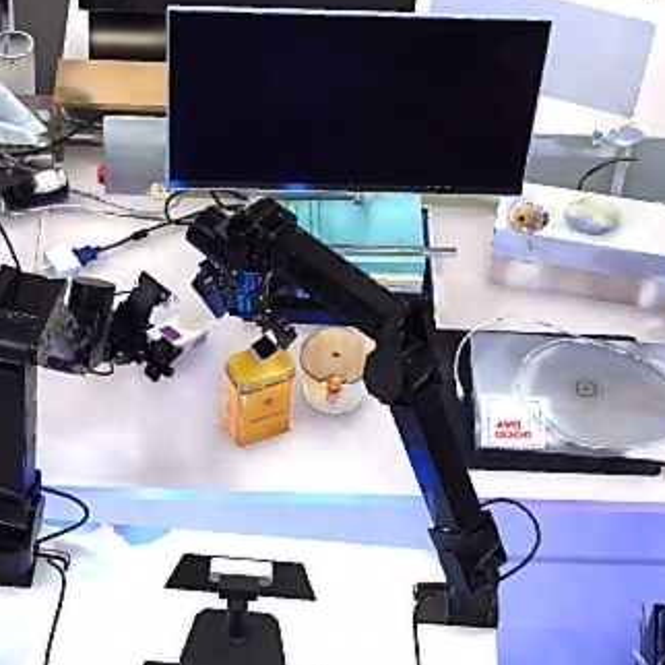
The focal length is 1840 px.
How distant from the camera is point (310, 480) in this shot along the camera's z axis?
257.7 centimetres

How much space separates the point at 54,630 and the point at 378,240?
79.4 cm

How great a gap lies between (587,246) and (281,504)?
0.969 metres

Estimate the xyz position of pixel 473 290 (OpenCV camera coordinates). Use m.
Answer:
(0.219, -0.066, 2.859)

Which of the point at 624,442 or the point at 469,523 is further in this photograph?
the point at 624,442

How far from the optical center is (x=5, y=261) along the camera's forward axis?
2831 millimetres

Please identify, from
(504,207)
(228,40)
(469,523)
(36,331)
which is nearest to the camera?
(36,331)

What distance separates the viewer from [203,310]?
9.146 ft

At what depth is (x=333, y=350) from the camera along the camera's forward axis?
2.640 m

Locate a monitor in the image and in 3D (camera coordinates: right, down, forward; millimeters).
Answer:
(436, 85), at (148, -349, 2595)

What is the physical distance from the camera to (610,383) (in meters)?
2.711

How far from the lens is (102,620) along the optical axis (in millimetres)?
2391

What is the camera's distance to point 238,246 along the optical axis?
7.543 feet

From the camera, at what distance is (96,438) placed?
102.41 inches

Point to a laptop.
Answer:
(610, 381)

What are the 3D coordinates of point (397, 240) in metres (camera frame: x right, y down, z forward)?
(0.098, -0.139, 2.783)

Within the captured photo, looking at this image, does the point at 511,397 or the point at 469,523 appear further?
the point at 511,397

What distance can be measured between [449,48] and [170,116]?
1.341 ft

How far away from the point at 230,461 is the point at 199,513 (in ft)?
2.923
